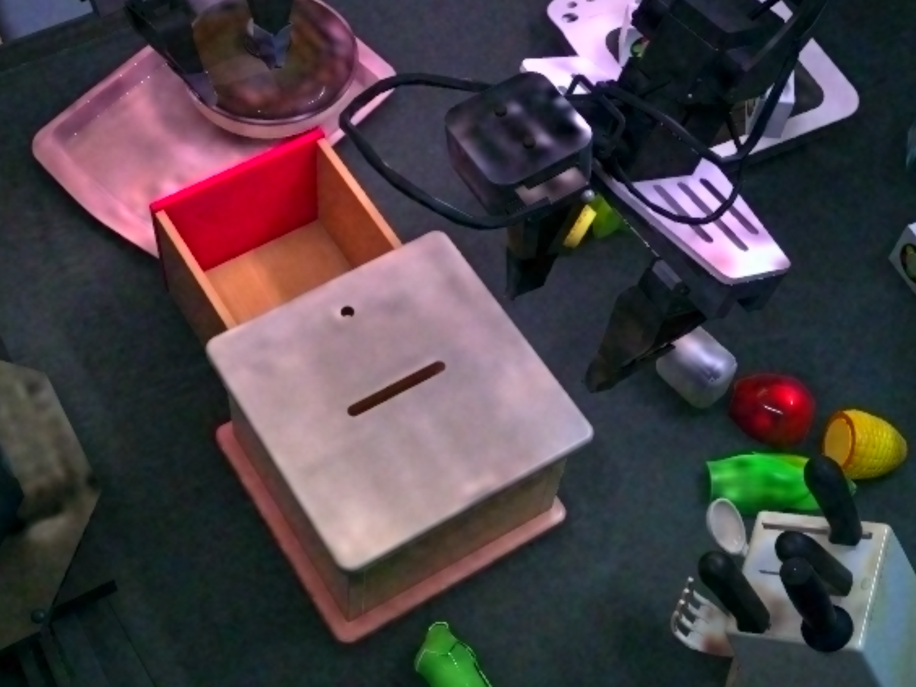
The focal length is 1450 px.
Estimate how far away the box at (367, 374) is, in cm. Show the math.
True size ≈ 27.2 cm
Opposite edges: (241, 164), (484, 569)
Apparent size = sqrt((484 - 241)^2 + (569 - 164)^2) = 472 px
Depth = focal length * true size / apparent size = 1450 * 27.2 / 472 = 83.6 cm
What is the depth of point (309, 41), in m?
0.965
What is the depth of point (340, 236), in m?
0.898
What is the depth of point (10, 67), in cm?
101.2
